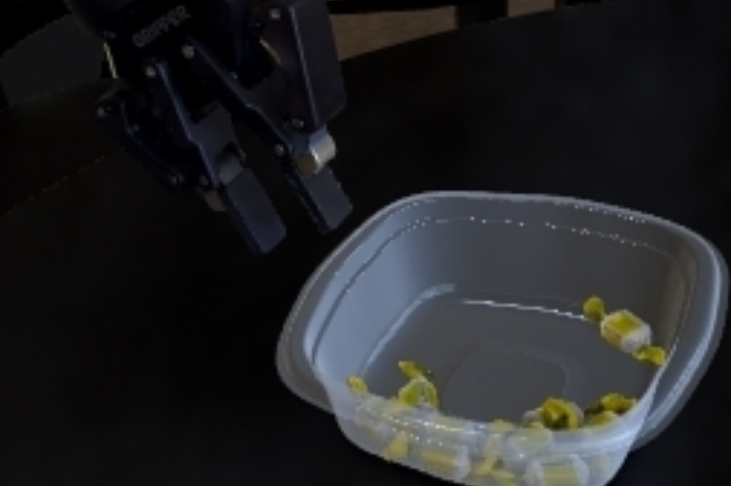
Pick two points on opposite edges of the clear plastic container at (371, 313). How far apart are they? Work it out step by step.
Real size ≈ 17.3 cm
Edges: (298, 296), (702, 377)
Size in pixels = √((702 − 298)² + (377 − 296)²) = 412 px
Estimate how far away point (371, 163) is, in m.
0.713
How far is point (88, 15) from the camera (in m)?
0.495
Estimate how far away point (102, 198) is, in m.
0.746
